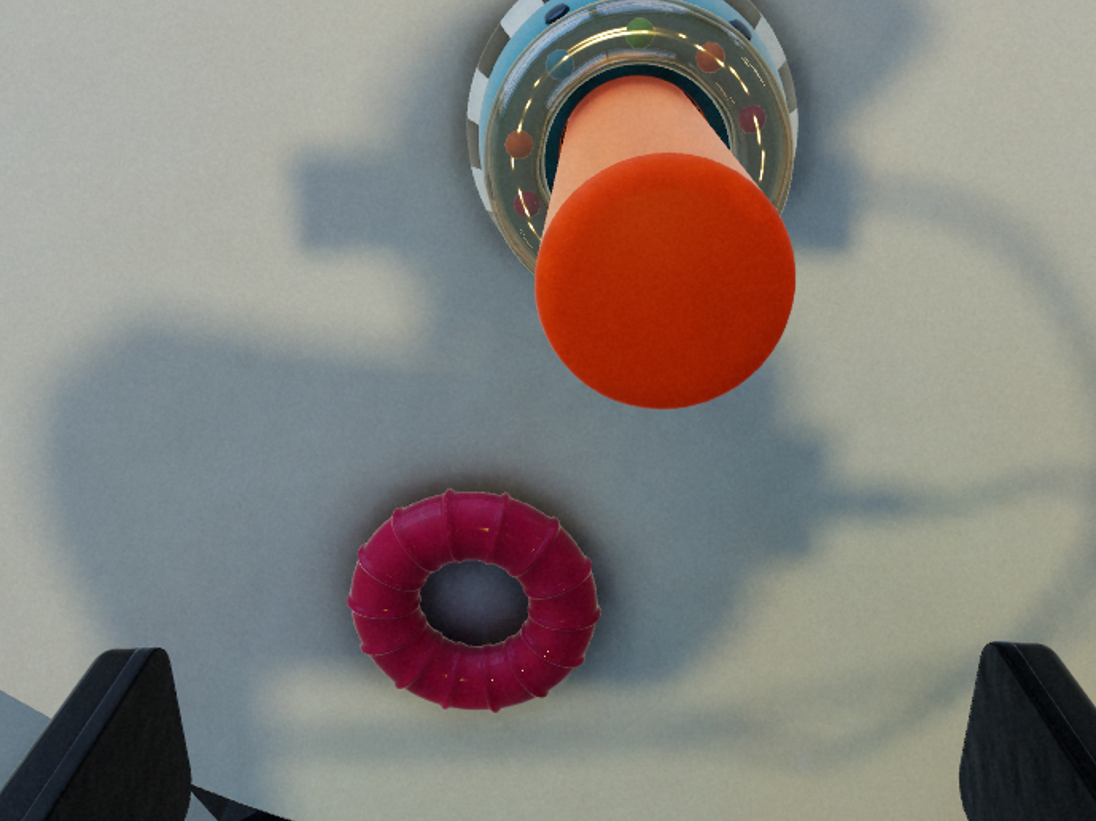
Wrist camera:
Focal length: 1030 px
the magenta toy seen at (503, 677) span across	9.4 cm
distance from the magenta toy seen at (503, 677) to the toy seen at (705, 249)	27.3 cm
